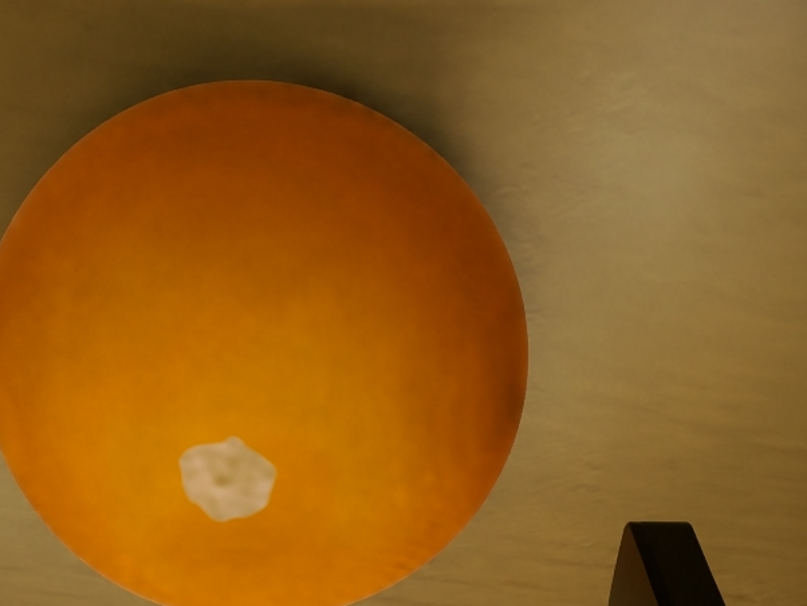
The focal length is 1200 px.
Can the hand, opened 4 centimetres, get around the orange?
nope
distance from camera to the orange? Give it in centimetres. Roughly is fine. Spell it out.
fourteen centimetres
